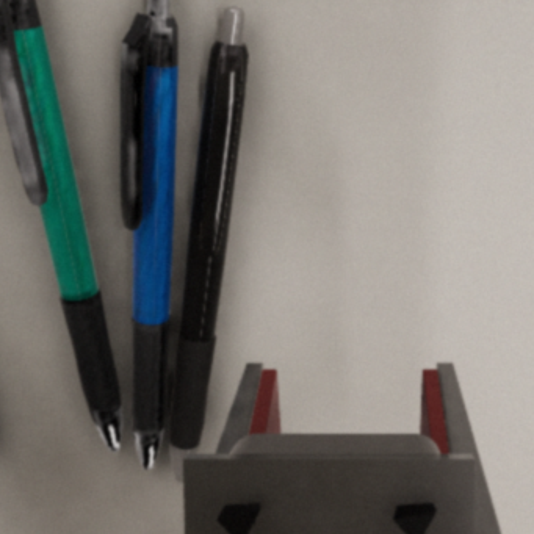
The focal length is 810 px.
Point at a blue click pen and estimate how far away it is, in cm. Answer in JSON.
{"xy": [155, 115], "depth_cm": 19.5}
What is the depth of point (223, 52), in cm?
18.7
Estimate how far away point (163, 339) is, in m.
0.23
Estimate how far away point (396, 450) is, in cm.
8.4
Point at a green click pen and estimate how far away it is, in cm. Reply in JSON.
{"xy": [24, 71], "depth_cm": 19.0}
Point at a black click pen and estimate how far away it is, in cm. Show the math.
Location: (216, 173)
Edges: (189, 225), (229, 229)
Size in pixels = √((229 − 189)² + (229 − 225)²) = 40 px
Actual size ≈ 1.0 cm
Depth = focal length × actual size ÷ size in pixels = 810 × 1.0 ÷ 40 = 20.2 cm
